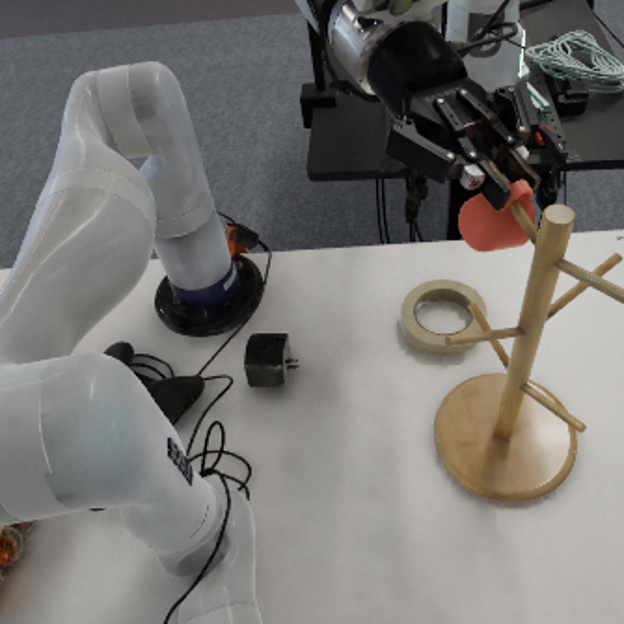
A gripper closing on the travel adapter @ (267, 349) needs an opening of about 68 millimetres.
From where the picture was taken, the red orange cup @ (507, 233) is about 472 millimetres away.
